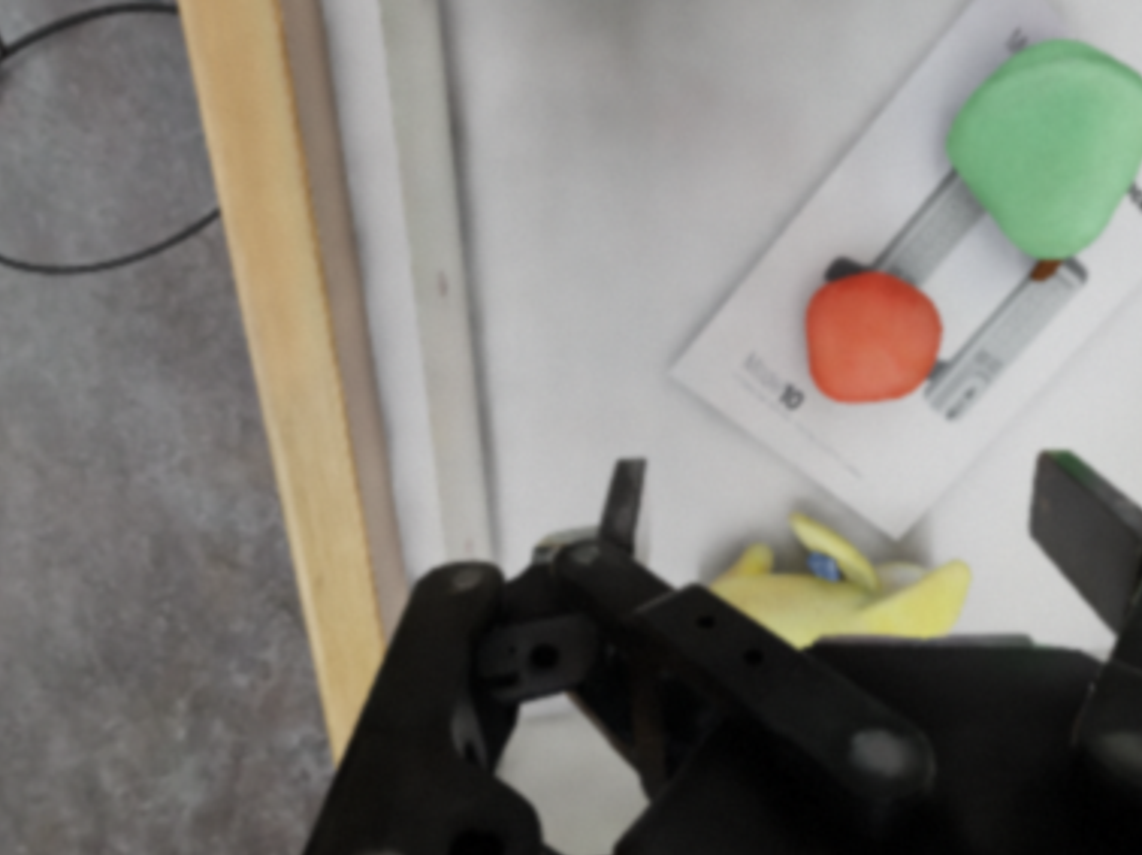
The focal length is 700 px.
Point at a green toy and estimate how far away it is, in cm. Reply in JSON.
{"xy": [1061, 95], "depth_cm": 23.5}
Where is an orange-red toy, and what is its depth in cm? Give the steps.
Pixel: (853, 348)
Edge pixels: (806, 338), (942, 338)
Size in pixels = 942 - 806 = 136 px
Physical size ~ 5.1 cm
Distance from the camera = focal length * physical size / size in pixels = 700 * 5.1 / 136 = 26.2 cm
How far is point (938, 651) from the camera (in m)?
0.095
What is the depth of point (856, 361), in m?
0.264
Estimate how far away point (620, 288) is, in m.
0.296
